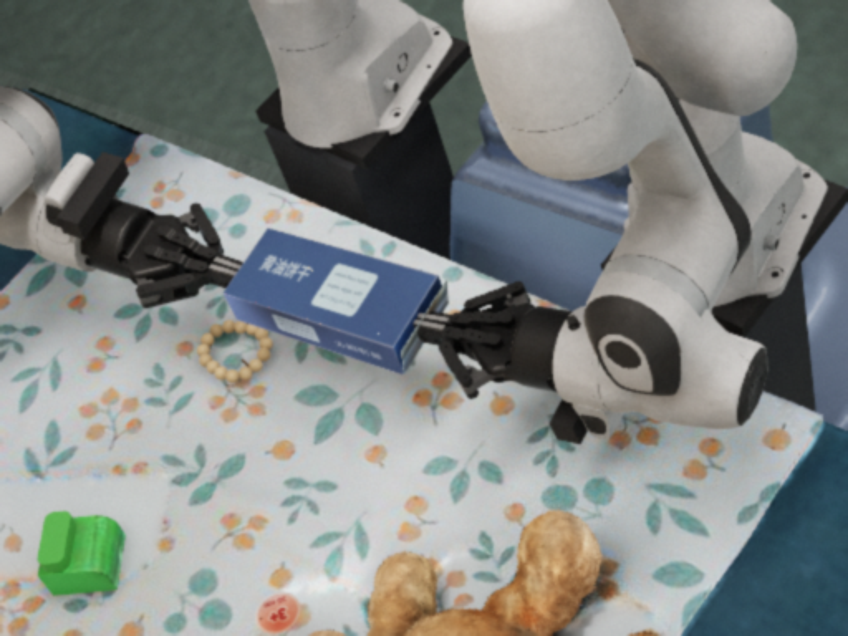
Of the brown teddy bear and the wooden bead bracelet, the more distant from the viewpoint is the wooden bead bracelet.
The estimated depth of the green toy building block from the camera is 5.7 ft.
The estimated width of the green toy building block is 0.3 ft.
